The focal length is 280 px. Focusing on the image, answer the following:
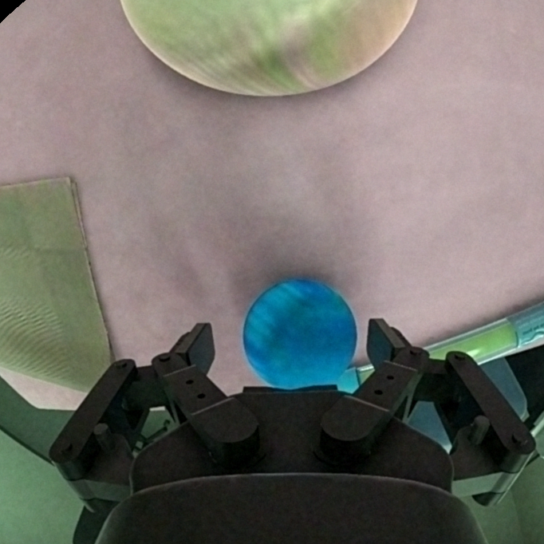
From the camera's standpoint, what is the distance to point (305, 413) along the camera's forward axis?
7.1 centimetres

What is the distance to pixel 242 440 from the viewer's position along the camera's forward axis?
52mm

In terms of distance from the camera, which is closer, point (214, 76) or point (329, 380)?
point (214, 76)

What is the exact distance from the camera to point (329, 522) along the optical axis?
0.019m

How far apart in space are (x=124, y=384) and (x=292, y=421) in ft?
0.207

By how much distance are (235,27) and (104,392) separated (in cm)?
12.1

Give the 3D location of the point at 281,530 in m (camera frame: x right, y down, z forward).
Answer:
(0.001, 0.023, 0.018)

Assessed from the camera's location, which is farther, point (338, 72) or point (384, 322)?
point (384, 322)

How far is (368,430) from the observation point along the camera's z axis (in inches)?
2.03

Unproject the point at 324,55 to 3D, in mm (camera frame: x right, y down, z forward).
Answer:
(15, -71, 72)

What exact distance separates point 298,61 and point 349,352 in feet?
0.417

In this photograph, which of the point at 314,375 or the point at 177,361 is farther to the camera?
the point at 314,375

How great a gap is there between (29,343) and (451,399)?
335 mm

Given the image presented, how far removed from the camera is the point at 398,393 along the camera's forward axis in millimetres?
67

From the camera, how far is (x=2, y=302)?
0.599ft

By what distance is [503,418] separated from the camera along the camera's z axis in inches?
2.09

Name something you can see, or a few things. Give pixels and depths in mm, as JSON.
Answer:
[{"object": "blue ball", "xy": [289, 341], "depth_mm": 124}]

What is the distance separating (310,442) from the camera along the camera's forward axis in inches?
2.34
